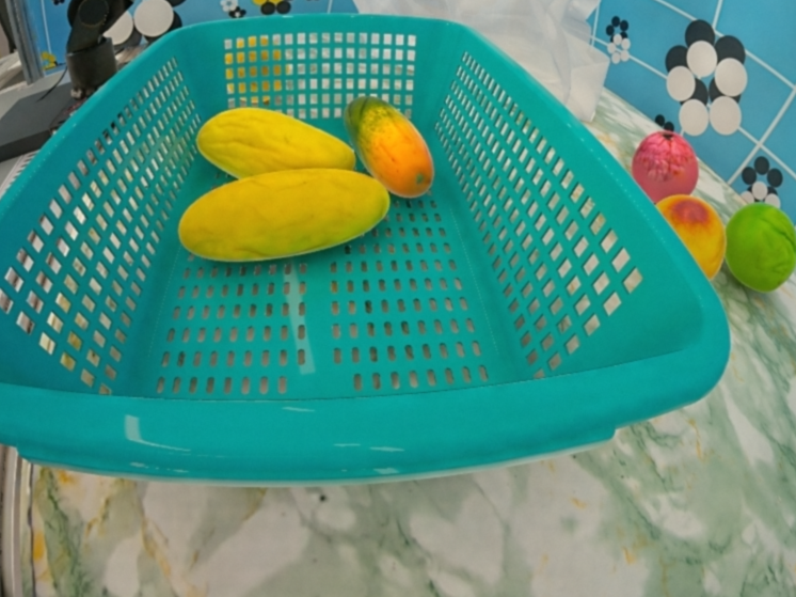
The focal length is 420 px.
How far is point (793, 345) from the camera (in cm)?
22.3
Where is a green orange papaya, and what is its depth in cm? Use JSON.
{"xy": [376, 124], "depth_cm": 27.0}
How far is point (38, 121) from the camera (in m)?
0.352
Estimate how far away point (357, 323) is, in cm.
21.8
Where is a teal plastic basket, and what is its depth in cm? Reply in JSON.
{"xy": [384, 427], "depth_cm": 7.4}
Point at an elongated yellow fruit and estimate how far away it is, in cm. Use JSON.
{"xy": [235, 233], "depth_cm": 20.9}
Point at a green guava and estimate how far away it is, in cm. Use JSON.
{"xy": [768, 260], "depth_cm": 22.3}
